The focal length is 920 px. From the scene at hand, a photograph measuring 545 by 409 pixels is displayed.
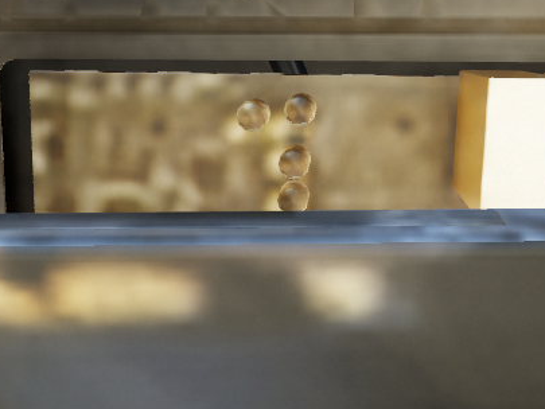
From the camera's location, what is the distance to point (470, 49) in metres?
0.179

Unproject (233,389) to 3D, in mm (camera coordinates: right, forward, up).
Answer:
(-3, 74, -15)

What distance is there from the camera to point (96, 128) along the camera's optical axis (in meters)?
0.179

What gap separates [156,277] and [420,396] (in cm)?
2.4

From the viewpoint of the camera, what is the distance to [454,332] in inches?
2.88

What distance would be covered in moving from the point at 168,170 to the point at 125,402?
108mm

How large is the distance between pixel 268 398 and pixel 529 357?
21mm

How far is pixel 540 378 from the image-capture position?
0.075m

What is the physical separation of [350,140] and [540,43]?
4.0cm

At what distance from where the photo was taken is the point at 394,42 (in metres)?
0.180

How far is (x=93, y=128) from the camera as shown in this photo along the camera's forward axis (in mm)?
179

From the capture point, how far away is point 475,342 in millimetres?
74

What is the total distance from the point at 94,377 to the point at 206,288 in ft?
0.040

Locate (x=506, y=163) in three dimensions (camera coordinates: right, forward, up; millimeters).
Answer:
(35, 140, 6)

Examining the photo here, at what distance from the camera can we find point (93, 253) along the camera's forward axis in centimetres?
7.1

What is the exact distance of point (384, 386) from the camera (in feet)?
0.245

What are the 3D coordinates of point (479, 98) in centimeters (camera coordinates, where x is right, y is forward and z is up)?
(3.2, 14.6, 1.6)
